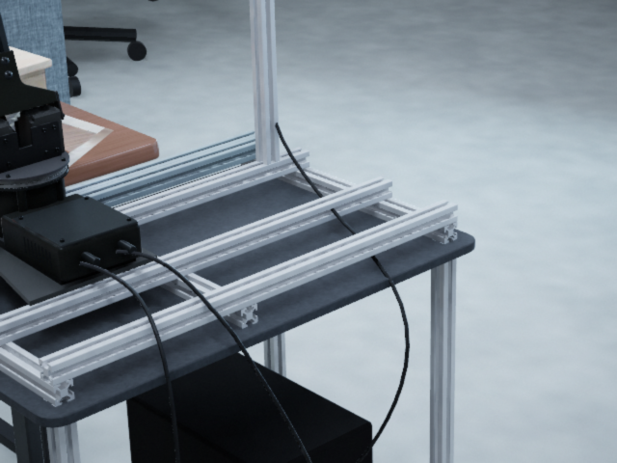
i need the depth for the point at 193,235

1.65 m.

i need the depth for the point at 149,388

1.35 m.

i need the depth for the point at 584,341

2.83 m.

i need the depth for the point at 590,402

2.63 m.

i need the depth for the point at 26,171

1.50 m.

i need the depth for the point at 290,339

2.88 m.

